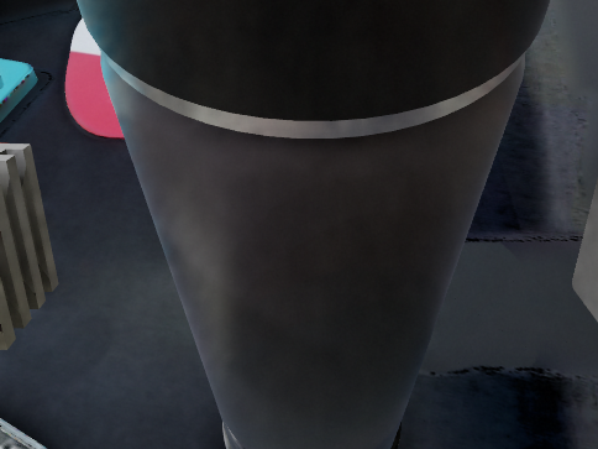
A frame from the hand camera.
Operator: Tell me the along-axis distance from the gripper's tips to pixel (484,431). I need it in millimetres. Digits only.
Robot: 56
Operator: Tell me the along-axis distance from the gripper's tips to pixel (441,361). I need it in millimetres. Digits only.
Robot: 75
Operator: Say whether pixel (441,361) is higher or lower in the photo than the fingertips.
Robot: Lower.
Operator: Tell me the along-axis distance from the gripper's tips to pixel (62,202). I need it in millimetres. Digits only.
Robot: 131
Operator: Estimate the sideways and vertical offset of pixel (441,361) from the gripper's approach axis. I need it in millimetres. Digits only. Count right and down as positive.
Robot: [39, 85]
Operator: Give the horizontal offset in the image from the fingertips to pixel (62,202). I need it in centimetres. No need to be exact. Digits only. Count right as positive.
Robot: -10
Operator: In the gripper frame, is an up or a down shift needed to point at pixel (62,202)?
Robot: down
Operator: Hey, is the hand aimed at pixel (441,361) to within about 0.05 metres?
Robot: Nope.
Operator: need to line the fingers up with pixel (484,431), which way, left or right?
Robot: right
